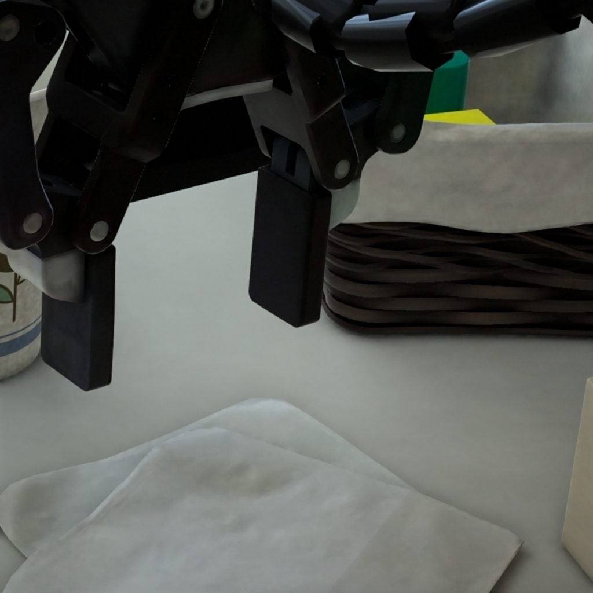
Could you check which is nearer to the camera, pixel (246,504) or pixel (308,58)?
=> Pixel (308,58)
Along the optical axis, what's the offset from pixel (265,243) to pixel (248,354) in mm?
=> 239 mm
Tell me how far into the scene pixel (553,31) sits, measured from the camera. Answer in mm.
=> 315 mm
whats closer to the camera pixel (299,500) or pixel (169,109)
=> Pixel (169,109)
